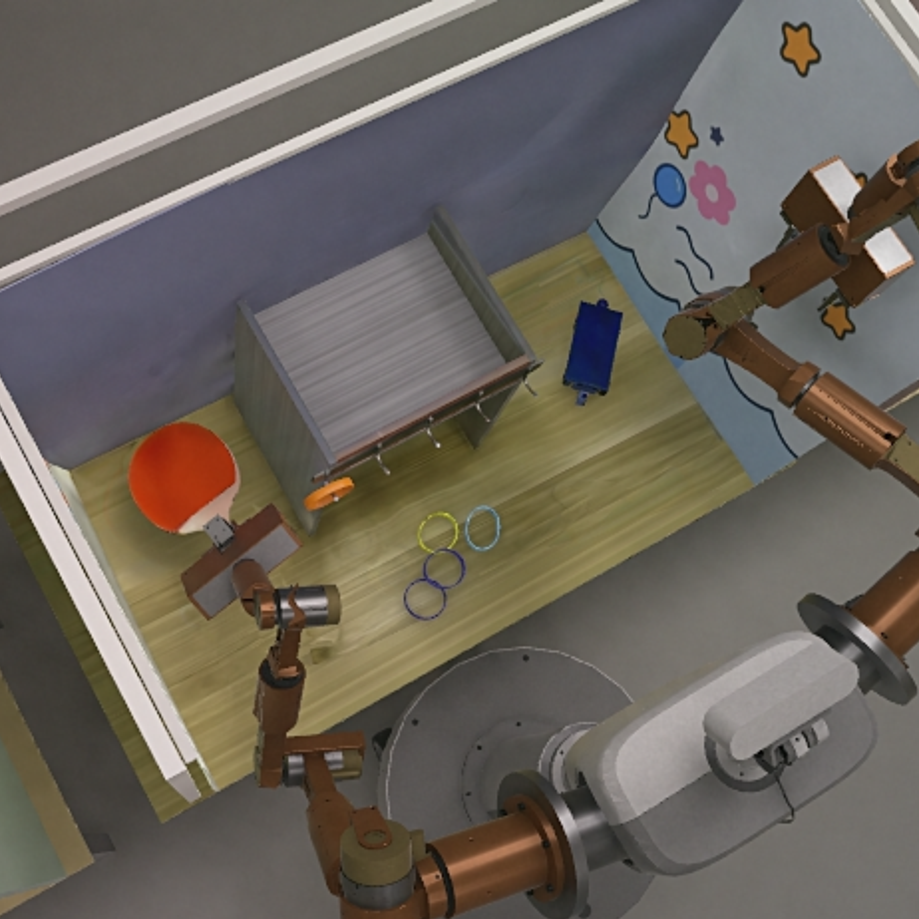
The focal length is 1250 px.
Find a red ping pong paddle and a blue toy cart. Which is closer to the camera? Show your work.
Red ping pong paddle: pixel (180, 468), depth ≈ 176.7 cm
Blue toy cart: pixel (587, 374), depth ≈ 206.9 cm
Depths: 176.7 < 206.9
Closer: red ping pong paddle
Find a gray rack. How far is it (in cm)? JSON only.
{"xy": [345, 406], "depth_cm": 171.3}
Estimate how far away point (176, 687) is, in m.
1.904
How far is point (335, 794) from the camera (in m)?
1.581
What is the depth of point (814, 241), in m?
1.369
